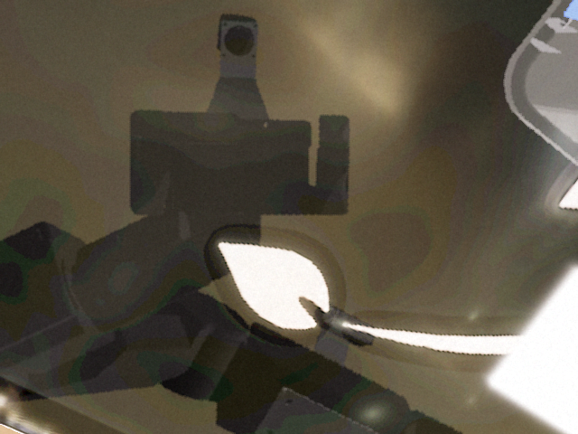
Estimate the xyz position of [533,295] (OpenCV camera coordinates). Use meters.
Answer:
(0.093, 0.030, 0.260)

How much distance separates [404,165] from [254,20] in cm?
7.3

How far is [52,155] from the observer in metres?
0.235

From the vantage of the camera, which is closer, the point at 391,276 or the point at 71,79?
the point at 71,79

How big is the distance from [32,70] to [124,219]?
59 millimetres

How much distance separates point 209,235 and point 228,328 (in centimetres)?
3.7

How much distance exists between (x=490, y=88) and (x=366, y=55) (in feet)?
0.151

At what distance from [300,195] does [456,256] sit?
0.063m

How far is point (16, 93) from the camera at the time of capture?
22.9cm

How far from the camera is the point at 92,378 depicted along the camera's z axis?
0.840 ft

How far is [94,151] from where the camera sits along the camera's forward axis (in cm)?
23.6

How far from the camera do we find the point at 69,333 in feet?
0.824

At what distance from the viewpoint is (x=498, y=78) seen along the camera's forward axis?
0.239 meters

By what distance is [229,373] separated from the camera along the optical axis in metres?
0.259

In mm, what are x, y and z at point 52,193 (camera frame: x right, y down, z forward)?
(-83, -8, 238)

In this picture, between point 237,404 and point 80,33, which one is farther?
point 237,404

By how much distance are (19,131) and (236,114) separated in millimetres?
74

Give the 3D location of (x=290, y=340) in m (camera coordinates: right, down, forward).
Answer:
(0.001, 0.047, 0.258)

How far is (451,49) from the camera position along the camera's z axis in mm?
236

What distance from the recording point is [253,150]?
239mm
